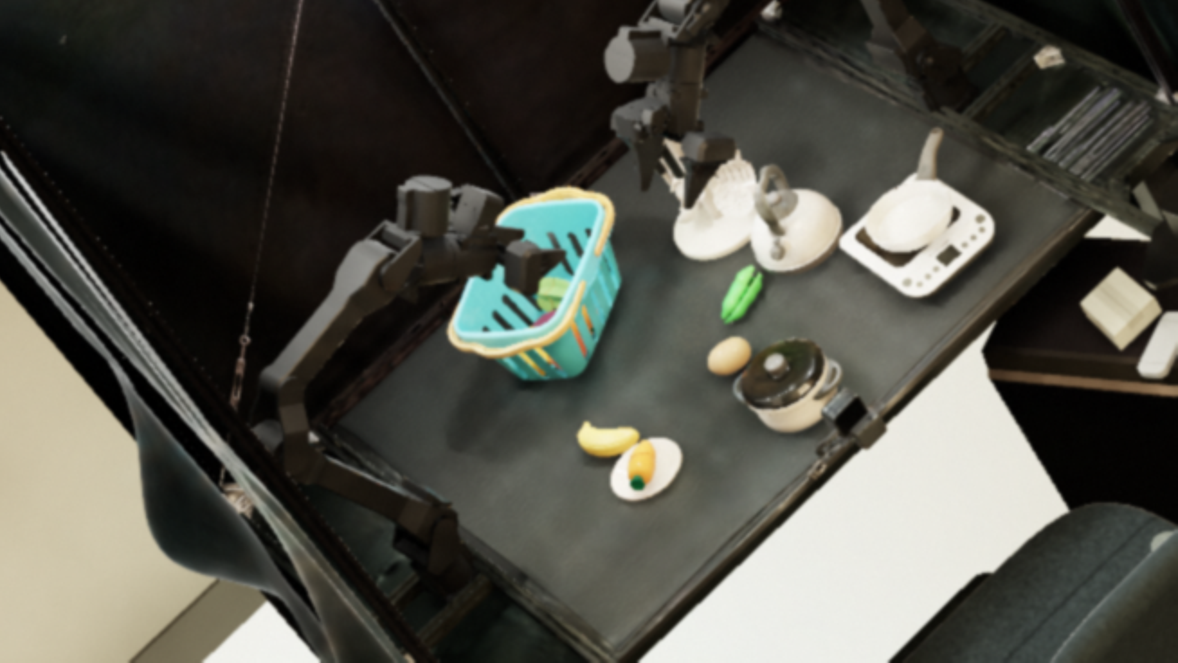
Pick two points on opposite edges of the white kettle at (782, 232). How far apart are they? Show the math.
Real span ≈ 11.8 cm
Edges: (761, 266), (810, 190)
Span in the image = sqrt((810 - 761)^2 + (266 - 190)^2) = 90 px
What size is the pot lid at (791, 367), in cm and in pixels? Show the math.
Real span ≈ 11.6 cm
Edges: (744, 399), (821, 348)
Span in the image = sqrt((821 - 744)^2 + (399 - 348)^2) = 92 px
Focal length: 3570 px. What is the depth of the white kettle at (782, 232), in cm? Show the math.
Depth = focal length * real span / span in the image = 3570 * 11.8 / 90 = 468.1 cm
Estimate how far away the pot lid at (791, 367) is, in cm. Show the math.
Depth = focal length * real span / span in the image = 3570 * 11.6 / 92 = 450.1 cm
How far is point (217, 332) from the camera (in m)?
4.80
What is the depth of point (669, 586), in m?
4.39
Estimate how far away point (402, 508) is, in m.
4.46
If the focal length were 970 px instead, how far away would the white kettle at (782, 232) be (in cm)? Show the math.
Depth = focal length * real span / span in the image = 970 * 11.8 / 90 = 127.2 cm
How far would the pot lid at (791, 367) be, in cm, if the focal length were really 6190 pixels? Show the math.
Depth = focal length * real span / span in the image = 6190 * 11.6 / 92 = 780.5 cm
